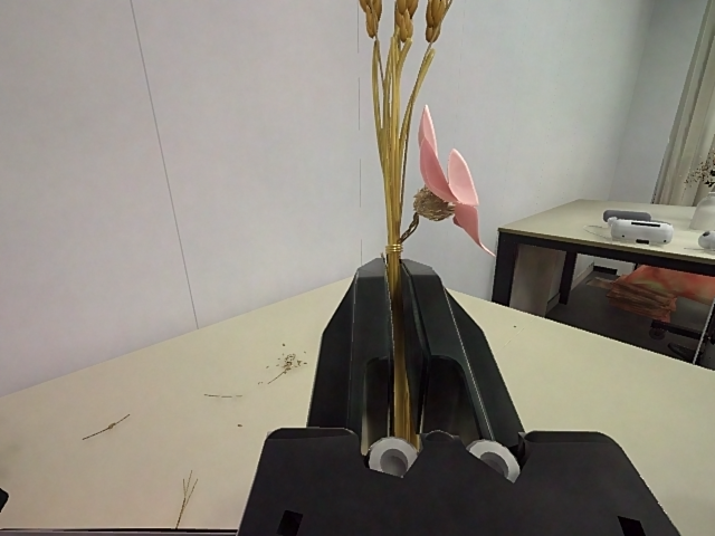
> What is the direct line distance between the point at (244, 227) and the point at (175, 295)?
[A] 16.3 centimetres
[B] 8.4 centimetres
A
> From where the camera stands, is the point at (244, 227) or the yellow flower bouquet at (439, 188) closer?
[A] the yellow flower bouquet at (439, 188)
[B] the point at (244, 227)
A
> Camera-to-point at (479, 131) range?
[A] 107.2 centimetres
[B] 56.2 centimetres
A
